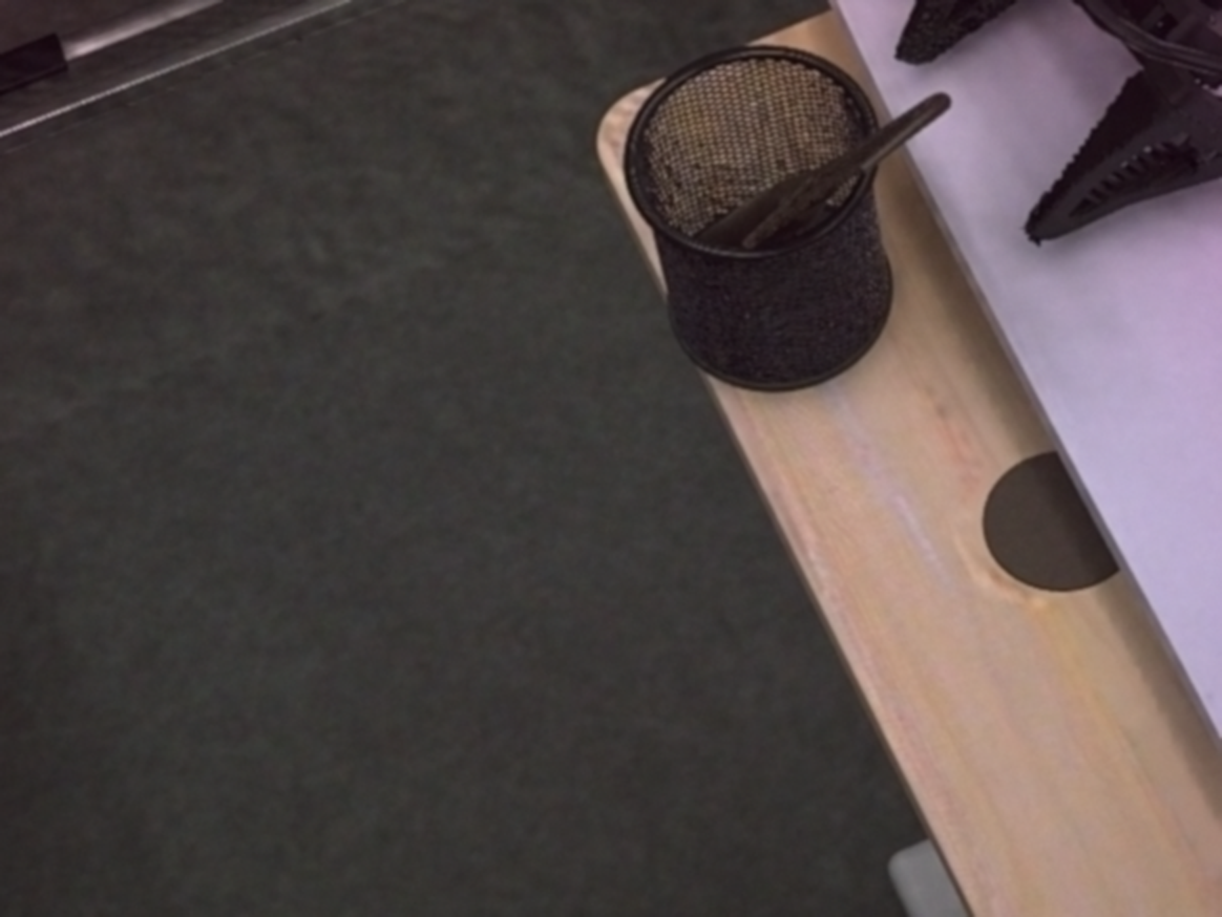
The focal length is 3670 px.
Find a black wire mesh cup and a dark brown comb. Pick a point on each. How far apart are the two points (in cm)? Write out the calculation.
Black wire mesh cup: at (745, 329), depth ≈ 131.5 cm
Dark brown comb: at (768, 211), depth ≈ 128.7 cm
Gap in the image plane ≈ 4.1 cm
Depth gap = 131.5 − 128.7 = 2.8 cm
Total distance = √(gap in the image plane² + depth gap²) = √(4.1² + 2.8²) = 5.0 cm
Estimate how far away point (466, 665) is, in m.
2.004
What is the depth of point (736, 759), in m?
1.952
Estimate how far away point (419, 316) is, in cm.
212.3
